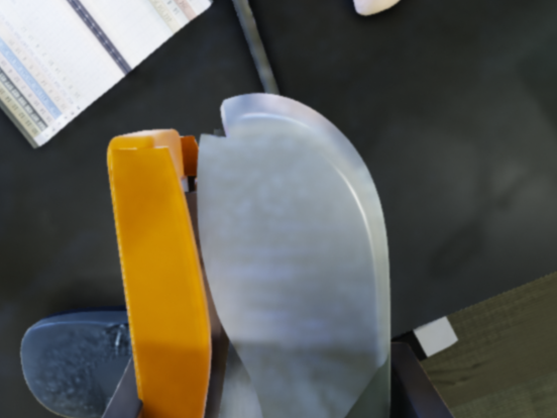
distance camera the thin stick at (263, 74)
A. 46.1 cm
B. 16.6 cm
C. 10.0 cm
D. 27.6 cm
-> D
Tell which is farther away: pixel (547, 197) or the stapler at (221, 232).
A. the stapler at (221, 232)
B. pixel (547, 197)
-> B
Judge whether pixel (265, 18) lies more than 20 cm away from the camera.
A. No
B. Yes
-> B
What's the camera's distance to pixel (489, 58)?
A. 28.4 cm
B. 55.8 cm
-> A
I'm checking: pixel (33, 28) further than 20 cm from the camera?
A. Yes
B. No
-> A
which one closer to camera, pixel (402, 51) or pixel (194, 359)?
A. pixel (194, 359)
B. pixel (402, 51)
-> A
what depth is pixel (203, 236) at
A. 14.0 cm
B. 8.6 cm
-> B
